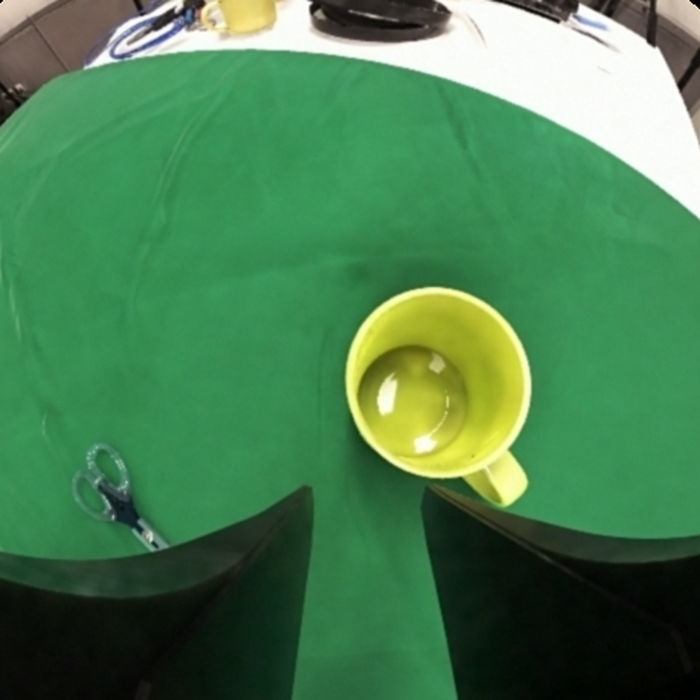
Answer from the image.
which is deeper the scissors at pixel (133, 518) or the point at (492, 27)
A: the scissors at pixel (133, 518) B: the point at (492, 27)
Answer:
B
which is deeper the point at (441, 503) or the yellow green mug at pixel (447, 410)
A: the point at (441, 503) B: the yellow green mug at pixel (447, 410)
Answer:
B
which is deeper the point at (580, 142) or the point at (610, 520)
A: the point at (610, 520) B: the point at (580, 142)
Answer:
B
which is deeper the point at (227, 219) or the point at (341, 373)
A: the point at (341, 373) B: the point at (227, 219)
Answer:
B
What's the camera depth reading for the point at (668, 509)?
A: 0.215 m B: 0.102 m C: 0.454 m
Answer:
A
